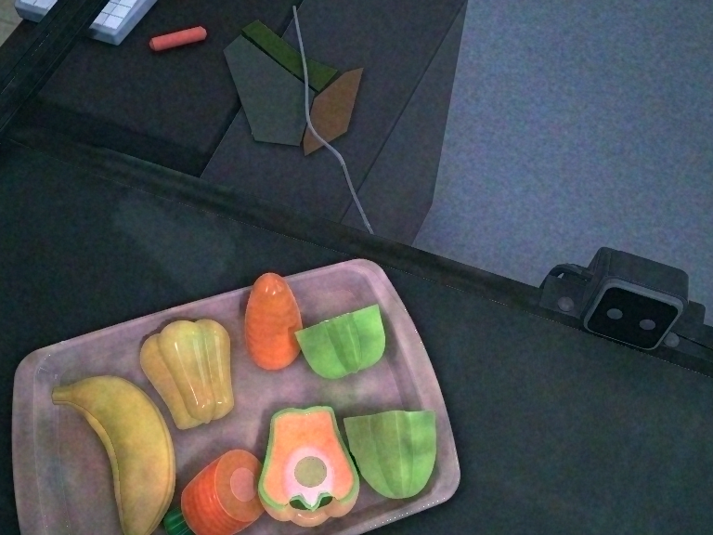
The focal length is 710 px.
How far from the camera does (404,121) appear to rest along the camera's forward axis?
33.71 inches

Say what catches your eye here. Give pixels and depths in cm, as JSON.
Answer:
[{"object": "light green toy fruit", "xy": [354, 348], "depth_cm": 36.9}, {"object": "yellow banana", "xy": [133, 450], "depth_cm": 35.2}, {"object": "green flat strip", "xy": [286, 58], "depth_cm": 85.9}, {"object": "yellow toy pepper", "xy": [187, 367], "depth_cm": 38.1}, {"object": "grey flat panel", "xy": [271, 89], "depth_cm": 83.6}]

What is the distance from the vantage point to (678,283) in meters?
0.381

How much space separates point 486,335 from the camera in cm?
41.9

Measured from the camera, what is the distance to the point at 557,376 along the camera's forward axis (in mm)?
407

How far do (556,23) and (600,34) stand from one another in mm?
98

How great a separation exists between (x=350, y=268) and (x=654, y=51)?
4.537 ft

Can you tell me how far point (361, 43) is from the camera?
0.877 meters

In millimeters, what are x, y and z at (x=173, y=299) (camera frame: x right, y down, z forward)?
(-110, 19, 429)

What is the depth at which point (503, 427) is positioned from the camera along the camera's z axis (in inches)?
15.47

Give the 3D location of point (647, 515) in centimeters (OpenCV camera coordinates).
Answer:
(15.1, 12.9, 37.1)

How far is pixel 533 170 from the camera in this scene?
1401mm

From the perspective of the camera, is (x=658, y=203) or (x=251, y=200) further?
(x=658, y=203)

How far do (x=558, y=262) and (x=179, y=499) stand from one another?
3.438ft

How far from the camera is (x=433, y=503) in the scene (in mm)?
362

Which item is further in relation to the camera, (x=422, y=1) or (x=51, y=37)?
(x=422, y=1)

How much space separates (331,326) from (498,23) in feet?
4.534

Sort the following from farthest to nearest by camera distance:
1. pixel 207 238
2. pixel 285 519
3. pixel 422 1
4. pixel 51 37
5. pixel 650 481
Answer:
1. pixel 422 1
2. pixel 51 37
3. pixel 207 238
4. pixel 650 481
5. pixel 285 519
